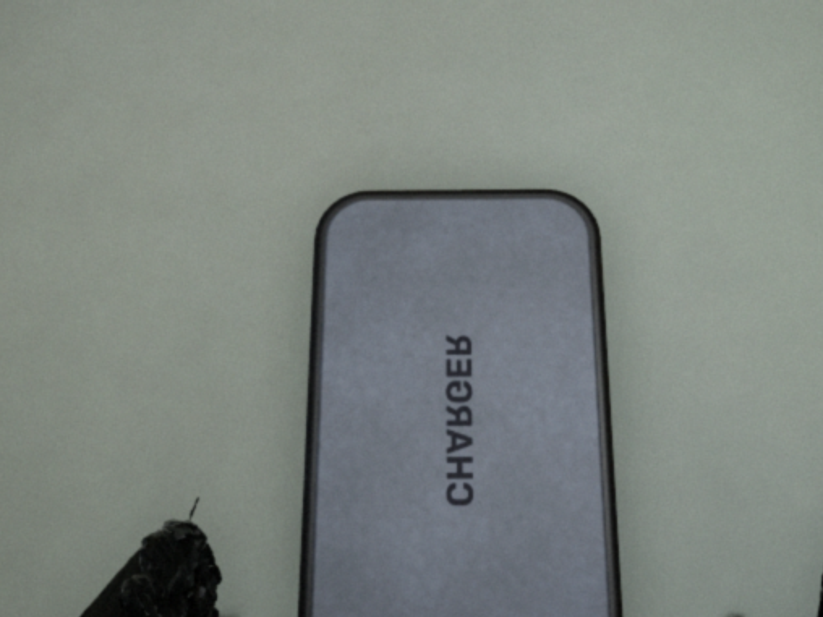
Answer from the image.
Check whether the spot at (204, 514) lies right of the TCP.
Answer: No.
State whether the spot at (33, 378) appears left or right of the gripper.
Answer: left
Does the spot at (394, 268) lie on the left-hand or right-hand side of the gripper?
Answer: left
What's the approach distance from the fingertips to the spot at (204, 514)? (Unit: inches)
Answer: 1
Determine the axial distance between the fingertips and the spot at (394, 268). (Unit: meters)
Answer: 0.04
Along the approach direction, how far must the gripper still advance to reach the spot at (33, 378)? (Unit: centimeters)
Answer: 5
